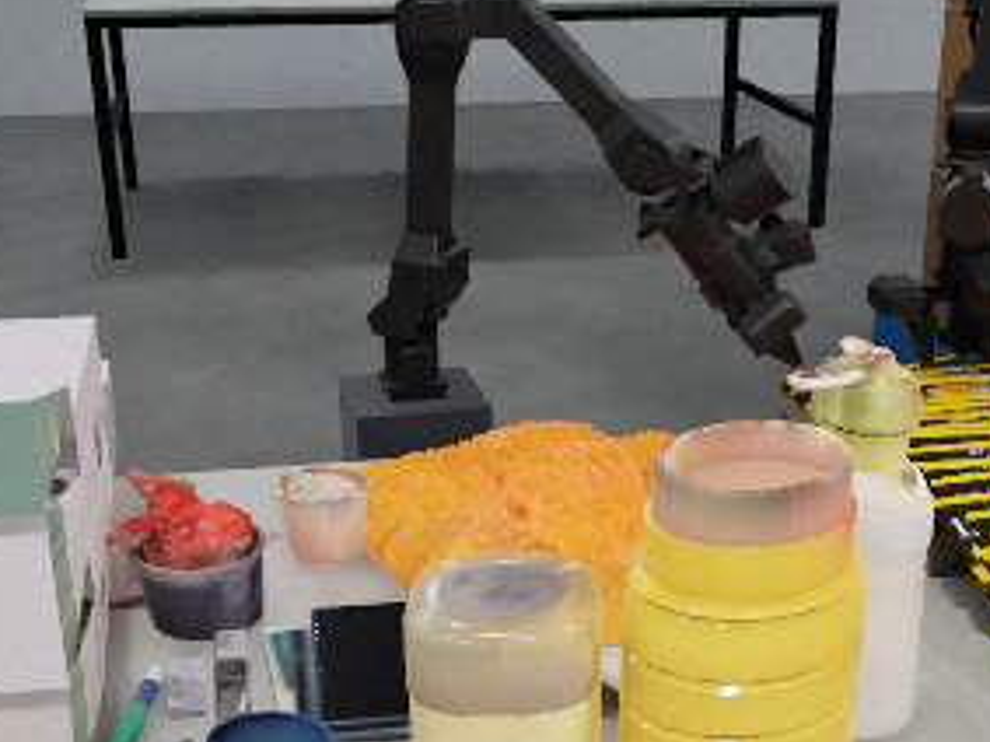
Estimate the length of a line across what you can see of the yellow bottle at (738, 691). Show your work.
True size ~ 13.2 cm
Edges: (619, 687), (856, 695)
Apparent size = sqrt((856 - 619)**2 + (695 - 687)**2) = 237 px
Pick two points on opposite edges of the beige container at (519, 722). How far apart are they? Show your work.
True size ~ 10.7 cm
Edges: (409, 714), (601, 714)
Apparent size = 601 - 409 = 192 px
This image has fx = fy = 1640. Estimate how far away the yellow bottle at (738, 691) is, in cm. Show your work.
Depth = focal length * true size / apparent size = 1640 * 13.2 / 237 = 91.3 cm
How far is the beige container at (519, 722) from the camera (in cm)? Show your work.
Depth = focal length * true size / apparent size = 1640 * 10.7 / 192 = 91.4 cm
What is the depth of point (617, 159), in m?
1.527
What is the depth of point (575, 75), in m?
1.520
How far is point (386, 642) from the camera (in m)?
1.166
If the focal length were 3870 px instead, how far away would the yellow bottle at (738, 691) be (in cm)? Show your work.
Depth = focal length * true size / apparent size = 3870 * 13.2 / 237 = 215.5 cm
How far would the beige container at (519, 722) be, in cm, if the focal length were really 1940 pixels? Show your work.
Depth = focal length * true size / apparent size = 1940 * 10.7 / 192 = 108.1 cm
